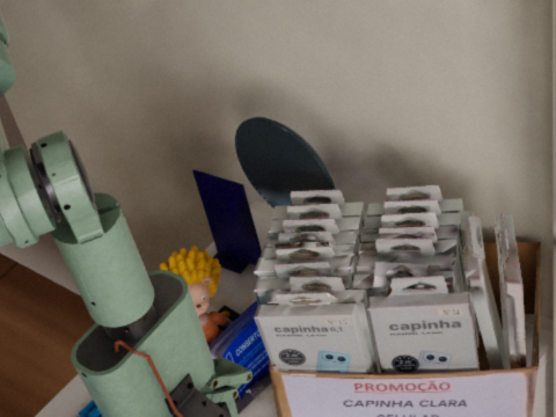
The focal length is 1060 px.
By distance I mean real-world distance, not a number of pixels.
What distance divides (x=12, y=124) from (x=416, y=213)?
157.9 cm

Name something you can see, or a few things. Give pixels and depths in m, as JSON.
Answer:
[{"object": "phone case pack", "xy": [294, 348], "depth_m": 0.930}, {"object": "dark round disc", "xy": [278, 173], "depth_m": 1.065}]

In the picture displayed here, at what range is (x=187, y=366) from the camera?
2.557 ft

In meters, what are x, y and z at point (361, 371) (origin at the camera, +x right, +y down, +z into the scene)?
(0.074, 0.144, 0.938)

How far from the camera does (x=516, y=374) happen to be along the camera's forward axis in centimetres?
90.8

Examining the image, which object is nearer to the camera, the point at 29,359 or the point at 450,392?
the point at 450,392

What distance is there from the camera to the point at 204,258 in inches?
41.89

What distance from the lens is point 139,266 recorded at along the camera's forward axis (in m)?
0.701

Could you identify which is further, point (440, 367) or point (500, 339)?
point (500, 339)

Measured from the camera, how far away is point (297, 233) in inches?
37.16

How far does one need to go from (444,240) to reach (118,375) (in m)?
0.341

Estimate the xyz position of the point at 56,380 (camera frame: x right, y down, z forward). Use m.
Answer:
(-0.530, 0.411, 2.532)

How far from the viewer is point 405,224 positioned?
948 mm

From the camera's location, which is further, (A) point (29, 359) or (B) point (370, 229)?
(A) point (29, 359)

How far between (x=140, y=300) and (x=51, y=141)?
0.438ft

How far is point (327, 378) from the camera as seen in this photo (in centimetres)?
94.1

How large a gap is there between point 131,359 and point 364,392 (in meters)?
0.293

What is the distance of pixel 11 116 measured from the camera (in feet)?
7.579
